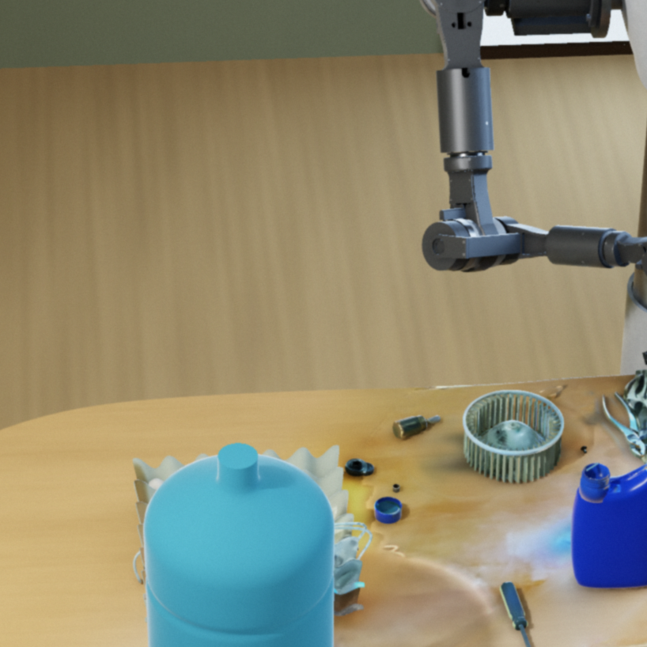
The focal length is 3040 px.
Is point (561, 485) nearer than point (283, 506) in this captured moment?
No

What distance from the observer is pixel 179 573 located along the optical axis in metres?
3.918

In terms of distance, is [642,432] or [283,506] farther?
[642,432]

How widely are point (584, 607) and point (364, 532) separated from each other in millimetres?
333

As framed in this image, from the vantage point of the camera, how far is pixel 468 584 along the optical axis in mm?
4379

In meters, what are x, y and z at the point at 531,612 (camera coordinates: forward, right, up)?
(4.332, 0.298, -0.413)

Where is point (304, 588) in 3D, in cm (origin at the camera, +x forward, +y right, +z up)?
(394.5, -2.5, -34.4)

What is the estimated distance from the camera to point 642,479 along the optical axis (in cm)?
425.6

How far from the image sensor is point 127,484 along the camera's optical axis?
455.2cm

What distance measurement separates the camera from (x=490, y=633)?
14.100ft

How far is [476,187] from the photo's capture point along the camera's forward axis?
458.9cm

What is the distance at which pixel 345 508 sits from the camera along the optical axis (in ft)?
14.484

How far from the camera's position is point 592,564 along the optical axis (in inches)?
170.63

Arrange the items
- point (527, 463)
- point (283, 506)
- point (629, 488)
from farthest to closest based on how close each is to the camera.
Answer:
point (527, 463), point (629, 488), point (283, 506)

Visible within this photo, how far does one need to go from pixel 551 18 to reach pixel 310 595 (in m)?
1.159

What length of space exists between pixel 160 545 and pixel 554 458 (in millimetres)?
855

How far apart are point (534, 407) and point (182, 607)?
0.874m
